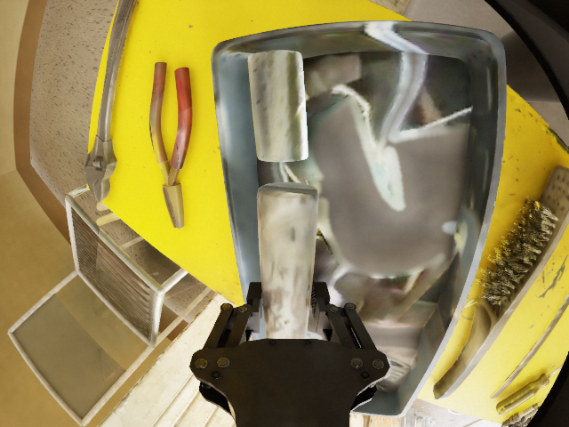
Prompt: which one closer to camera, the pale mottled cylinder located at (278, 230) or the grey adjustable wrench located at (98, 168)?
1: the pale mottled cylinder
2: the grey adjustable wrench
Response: 1

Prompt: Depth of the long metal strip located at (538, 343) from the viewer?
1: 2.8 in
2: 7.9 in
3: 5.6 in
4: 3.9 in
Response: 2

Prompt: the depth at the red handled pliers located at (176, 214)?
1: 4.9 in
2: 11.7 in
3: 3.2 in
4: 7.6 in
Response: 2

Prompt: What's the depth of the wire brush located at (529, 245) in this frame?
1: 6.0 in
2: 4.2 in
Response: 1

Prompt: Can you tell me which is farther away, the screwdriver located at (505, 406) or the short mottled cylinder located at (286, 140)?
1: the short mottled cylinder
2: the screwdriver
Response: 2

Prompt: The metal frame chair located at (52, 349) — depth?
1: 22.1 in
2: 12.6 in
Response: 1

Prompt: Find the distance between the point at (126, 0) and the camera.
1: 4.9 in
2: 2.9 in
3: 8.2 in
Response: 3

